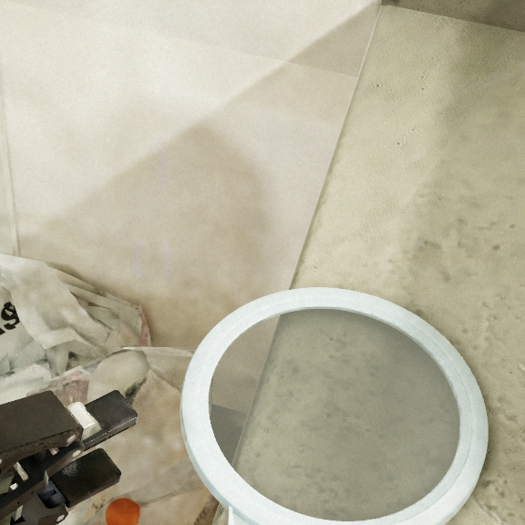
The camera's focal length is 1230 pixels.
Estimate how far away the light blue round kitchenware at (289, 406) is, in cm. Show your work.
Physical size ≈ 18.5 cm
Endpoints: (180, 406), (484, 406)
Size in pixels = 484 − 180 = 304 px
Depth = focal length × physical size ÷ size in pixels = 1230 × 18.5 ÷ 304 = 74.9 cm
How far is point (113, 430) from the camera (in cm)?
65.0
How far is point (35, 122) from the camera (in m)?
1.285
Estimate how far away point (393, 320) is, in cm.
79.1
